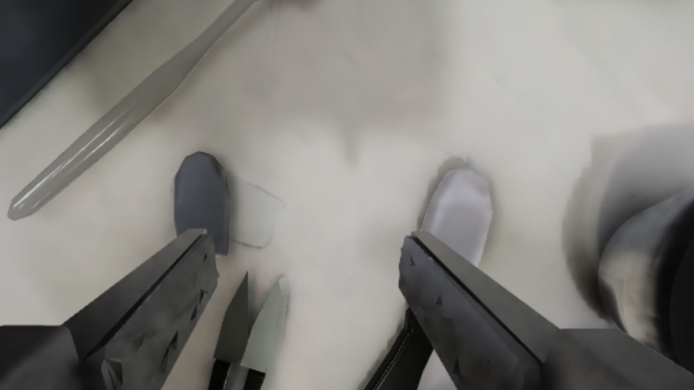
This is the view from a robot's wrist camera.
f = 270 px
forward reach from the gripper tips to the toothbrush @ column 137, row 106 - 2.5 in
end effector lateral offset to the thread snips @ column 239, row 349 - Left: 1.3 in
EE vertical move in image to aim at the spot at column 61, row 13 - Up
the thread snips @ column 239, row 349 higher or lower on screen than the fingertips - Lower
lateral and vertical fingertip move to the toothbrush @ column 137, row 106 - Left: 2.9 in / up: 1.6 in
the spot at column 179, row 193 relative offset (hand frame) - Left: 2.3 in / up: 0.1 in / forward: 2.3 in
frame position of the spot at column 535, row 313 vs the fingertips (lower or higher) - Lower
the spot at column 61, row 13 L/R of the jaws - Left
